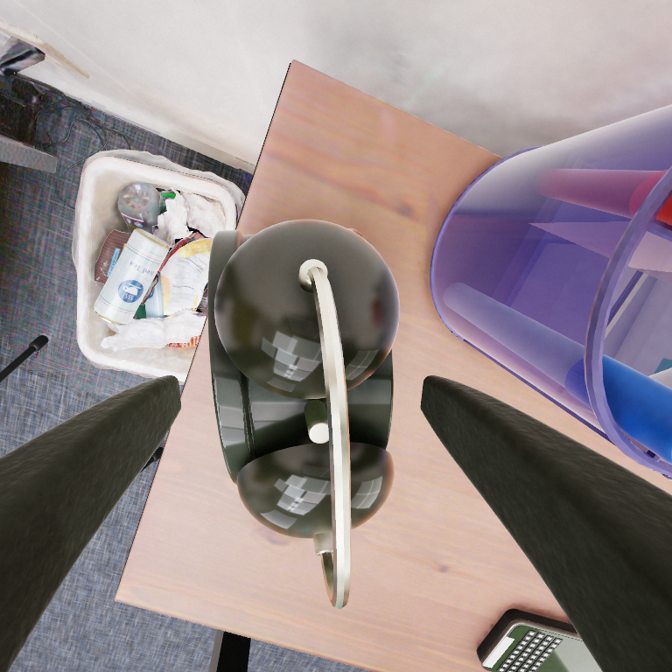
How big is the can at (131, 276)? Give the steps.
Actual size ≈ 15.1 cm
Edges: (107, 321), (153, 235)
Apparent size = √((153 - 107)² + (321 - 235)²) = 98 px
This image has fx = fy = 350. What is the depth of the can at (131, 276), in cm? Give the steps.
Distance = focal length × actual size / apparent size = 350 × 15.1 / 98 = 53.9 cm
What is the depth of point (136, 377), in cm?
101.0
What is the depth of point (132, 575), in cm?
24.7
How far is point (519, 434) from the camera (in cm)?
7.1
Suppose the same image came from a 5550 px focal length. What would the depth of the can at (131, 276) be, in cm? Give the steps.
Distance = focal length × actual size / apparent size = 5550 × 15.1 / 98 = 855.2 cm
